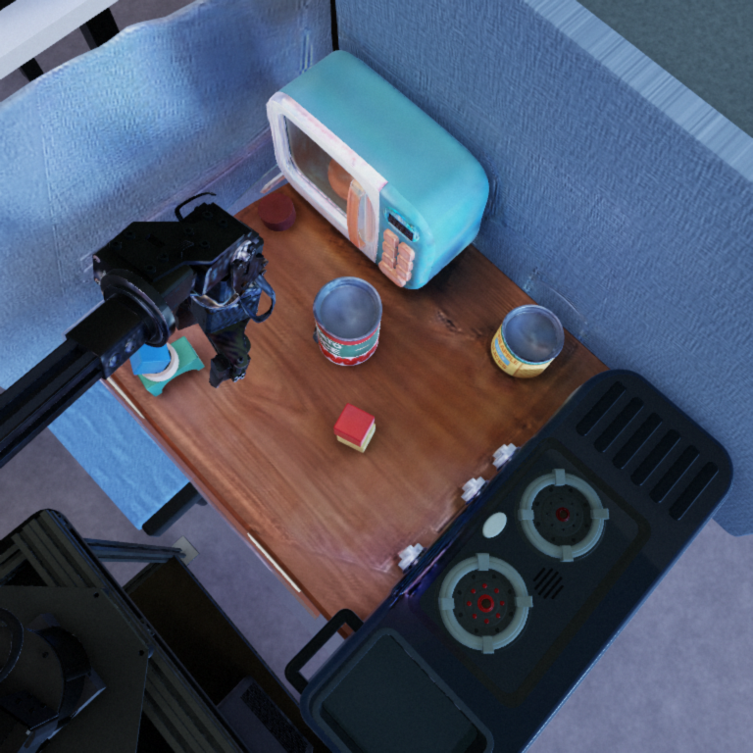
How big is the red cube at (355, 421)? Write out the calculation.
Physical span ≈ 3.6 cm
Edge pixels: (346, 440), (361, 409)
Span in the image = sqrt((361 - 346)^2 + (440 - 409)^2) = 34 px
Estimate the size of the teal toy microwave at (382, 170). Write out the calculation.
Physical span ≈ 23.7 cm
Edge pixels: (289, 82), (464, 248)
Span in the image = sqrt((464 - 289)^2 + (248 - 82)^2) = 241 px
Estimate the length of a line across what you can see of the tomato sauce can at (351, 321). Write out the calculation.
Physical span ≈ 6.3 cm
Edge pixels: (315, 321), (380, 321)
Span in the image = 380 - 315 = 65 px
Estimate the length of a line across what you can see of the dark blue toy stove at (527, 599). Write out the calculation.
Physical span ≈ 18.2 cm
Edge pixels: (452, 518), (592, 668)
Span in the image = sqrt((592 - 452)^2 + (668 - 518)^2) = 205 px
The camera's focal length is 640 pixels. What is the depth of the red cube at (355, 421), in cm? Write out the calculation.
Distance from the camera = focal length * physical span / span in the image = 640 * 3.6 / 34 = 67.8 cm
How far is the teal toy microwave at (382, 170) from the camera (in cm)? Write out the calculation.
Distance from the camera = focal length * physical span / span in the image = 640 * 23.7 / 241 = 62.9 cm
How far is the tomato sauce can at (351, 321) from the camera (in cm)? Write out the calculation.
Distance from the camera = focal length * physical span / span in the image = 640 * 6.3 / 65 = 62.0 cm
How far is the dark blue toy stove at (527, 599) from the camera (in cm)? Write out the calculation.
Distance from the camera = focal length * physical span / span in the image = 640 * 18.2 / 205 = 56.8 cm
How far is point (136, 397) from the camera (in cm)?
68.3
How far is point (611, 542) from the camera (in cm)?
62.0
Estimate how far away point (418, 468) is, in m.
0.674
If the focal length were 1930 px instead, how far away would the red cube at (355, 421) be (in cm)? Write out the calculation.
Distance from the camera = focal length * physical span / span in the image = 1930 * 3.6 / 34 = 204.4 cm
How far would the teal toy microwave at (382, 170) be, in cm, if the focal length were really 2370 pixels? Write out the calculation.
Distance from the camera = focal length * physical span / span in the image = 2370 * 23.7 / 241 = 233.1 cm
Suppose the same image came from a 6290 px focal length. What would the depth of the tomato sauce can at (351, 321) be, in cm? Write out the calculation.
Distance from the camera = focal length * physical span / span in the image = 6290 * 6.3 / 65 = 609.6 cm
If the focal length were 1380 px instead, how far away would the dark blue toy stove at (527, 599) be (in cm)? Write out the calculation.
Distance from the camera = focal length * physical span / span in the image = 1380 * 18.2 / 205 = 122.5 cm
